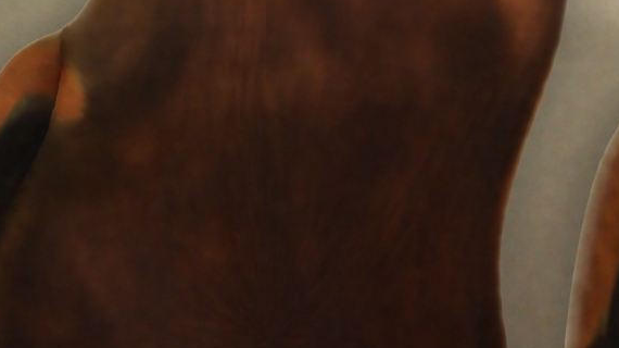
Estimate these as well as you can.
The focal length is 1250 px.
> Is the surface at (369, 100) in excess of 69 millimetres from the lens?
yes
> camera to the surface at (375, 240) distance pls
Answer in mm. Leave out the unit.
130
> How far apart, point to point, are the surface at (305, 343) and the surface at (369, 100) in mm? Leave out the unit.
26
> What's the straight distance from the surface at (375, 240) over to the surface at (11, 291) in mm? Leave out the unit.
37
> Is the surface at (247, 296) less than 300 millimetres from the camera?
yes
